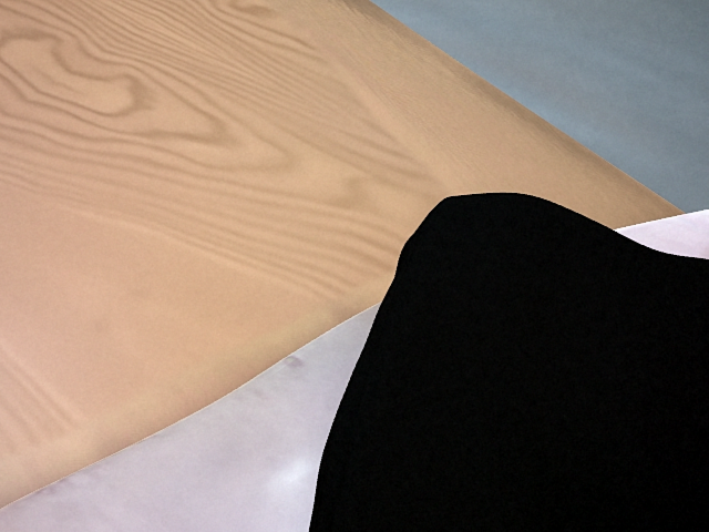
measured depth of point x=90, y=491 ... 55.0 centimeters
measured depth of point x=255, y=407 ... 59.0 centimeters
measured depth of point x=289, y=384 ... 59.9 centimeters
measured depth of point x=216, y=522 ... 55.3 centimeters
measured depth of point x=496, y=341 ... 54.3 centimeters
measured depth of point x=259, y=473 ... 57.2 centimeters
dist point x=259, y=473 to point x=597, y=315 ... 14.9 centimeters
